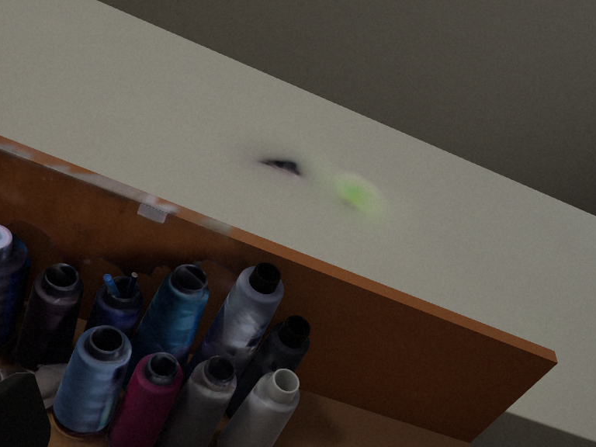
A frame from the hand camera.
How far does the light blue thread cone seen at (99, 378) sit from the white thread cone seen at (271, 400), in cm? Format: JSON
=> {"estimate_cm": 15.5}
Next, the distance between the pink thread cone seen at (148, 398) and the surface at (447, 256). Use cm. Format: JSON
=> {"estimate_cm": 57.7}
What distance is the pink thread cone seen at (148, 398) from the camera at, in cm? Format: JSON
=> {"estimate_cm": 56.5}
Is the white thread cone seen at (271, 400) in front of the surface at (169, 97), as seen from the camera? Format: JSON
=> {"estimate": true}
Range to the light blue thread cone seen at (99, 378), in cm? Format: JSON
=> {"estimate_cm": 56.9}
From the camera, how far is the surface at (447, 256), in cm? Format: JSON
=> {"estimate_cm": 99.8}
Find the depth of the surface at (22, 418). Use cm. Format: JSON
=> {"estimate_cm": 10.3}
